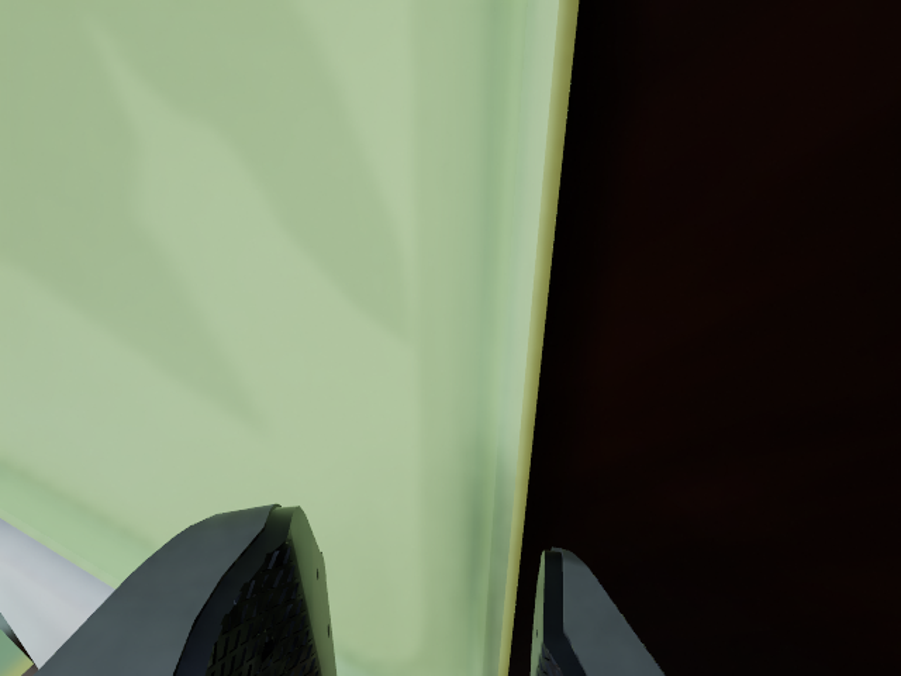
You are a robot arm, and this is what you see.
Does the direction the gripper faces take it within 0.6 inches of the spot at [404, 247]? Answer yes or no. no
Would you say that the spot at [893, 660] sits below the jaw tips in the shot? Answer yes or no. yes
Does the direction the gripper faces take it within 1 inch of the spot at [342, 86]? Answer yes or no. no
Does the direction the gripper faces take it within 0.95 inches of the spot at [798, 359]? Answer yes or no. no
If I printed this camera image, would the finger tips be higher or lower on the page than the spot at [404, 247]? lower
